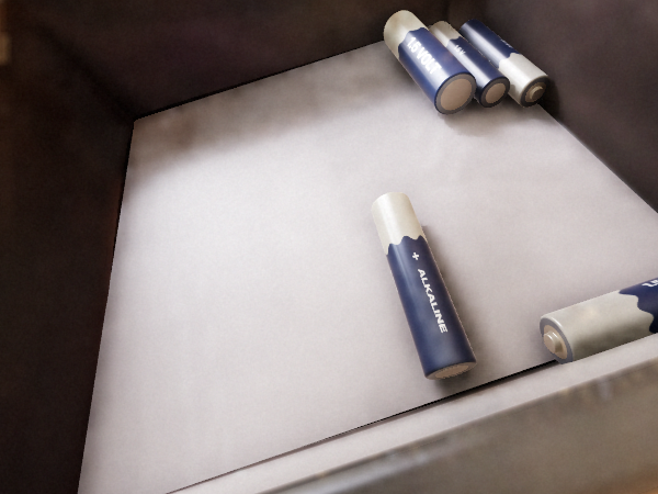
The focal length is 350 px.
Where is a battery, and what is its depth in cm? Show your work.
Location: (398, 232)
Opposite edges: (391, 192), (453, 376)
Size in the image = sqrt((453 - 391)^2 + (376 - 192)^2) = 194 px
Actual size ≈ 4.3 cm
Depth = focal length * actual size / size in the image = 350 * 4.3 / 194 = 7.8 cm
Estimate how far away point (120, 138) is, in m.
0.134
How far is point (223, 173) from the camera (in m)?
0.118
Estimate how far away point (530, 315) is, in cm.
7.5
